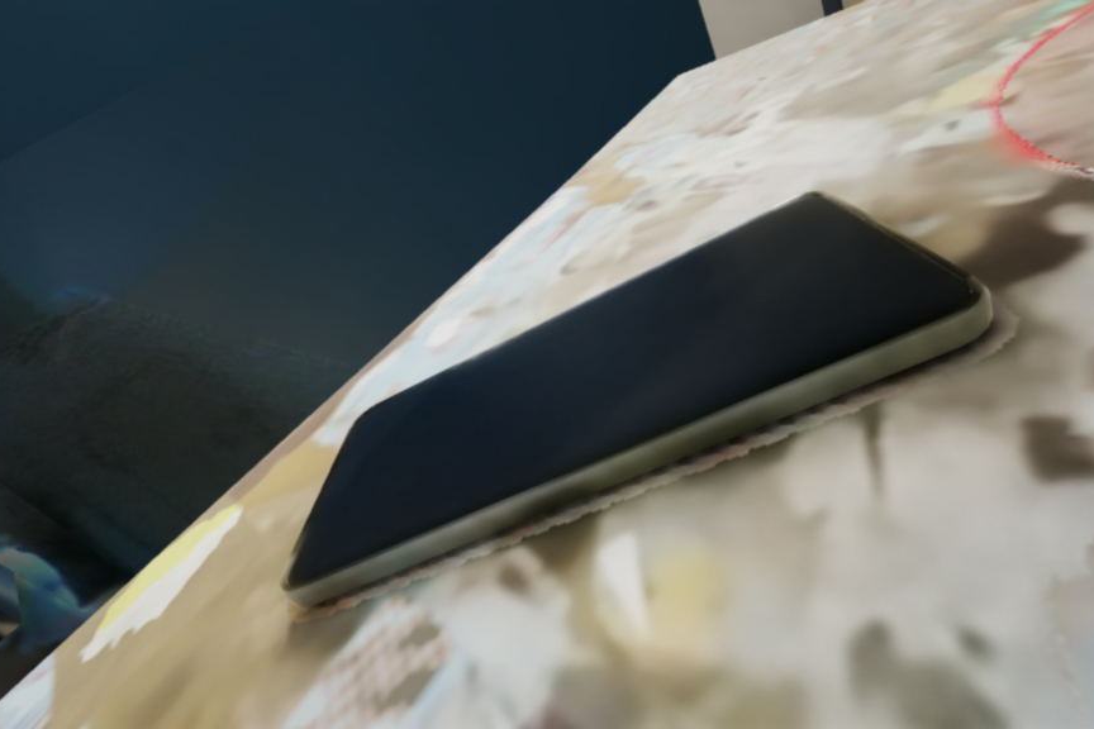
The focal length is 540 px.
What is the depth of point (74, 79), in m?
0.872
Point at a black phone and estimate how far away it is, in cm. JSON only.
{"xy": [888, 308], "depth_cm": 10.3}
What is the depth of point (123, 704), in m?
0.142
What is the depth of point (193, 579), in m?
0.176
